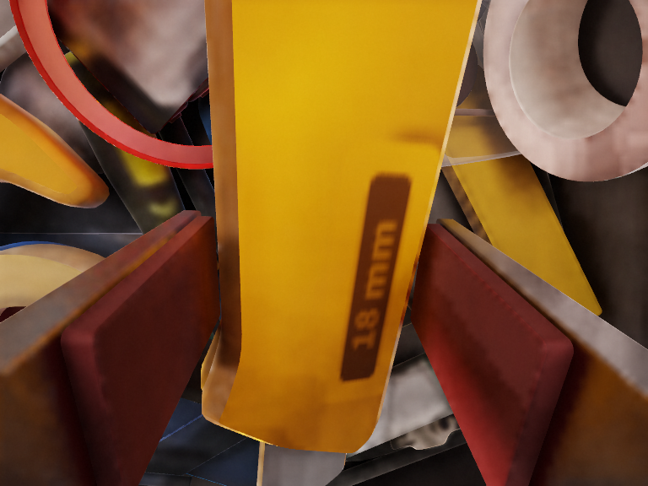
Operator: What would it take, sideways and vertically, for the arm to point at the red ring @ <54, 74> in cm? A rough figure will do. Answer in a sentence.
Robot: To line the gripper up with the red ring @ <54, 74>, it should move 6 cm to the left and 4 cm up.
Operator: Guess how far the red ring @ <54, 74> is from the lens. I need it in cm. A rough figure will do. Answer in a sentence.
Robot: The estimated depth of the red ring @ <54, 74> from the camera is 8 cm.
